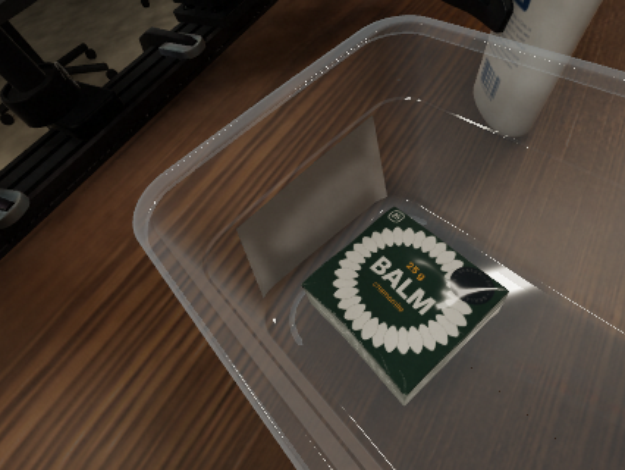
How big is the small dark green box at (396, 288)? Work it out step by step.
Actual size: about 6.5 cm
Opposite edges: (350, 242), (459, 350)
Apparent size = sqrt((459 - 350)^2 + (350 - 242)^2) = 153 px
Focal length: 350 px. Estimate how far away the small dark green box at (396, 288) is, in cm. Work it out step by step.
Depth = focal length * actual size / apparent size = 350 * 6.5 / 153 = 14.9 cm
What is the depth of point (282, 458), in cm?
15.3
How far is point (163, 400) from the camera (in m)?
0.177
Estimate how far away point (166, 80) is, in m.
0.312
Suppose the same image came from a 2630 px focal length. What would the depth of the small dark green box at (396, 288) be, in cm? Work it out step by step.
Depth = focal length * actual size / apparent size = 2630 * 6.5 / 153 = 111.7 cm
